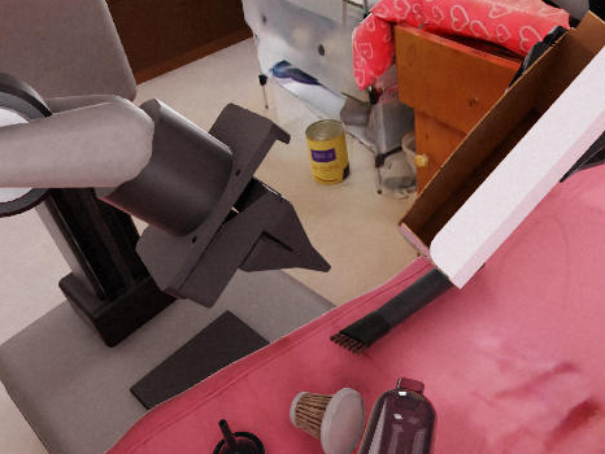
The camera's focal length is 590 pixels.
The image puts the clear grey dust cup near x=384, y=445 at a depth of 0.386m.
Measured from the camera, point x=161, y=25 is 2.018m away.
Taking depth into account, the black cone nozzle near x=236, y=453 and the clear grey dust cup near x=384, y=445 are 0.115m apart.
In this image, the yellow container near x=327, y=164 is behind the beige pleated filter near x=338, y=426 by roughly 1.035m.
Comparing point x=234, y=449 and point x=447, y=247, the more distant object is point x=234, y=449.
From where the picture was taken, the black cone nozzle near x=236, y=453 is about 0.432m away.
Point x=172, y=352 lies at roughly 0.935m from the camera.
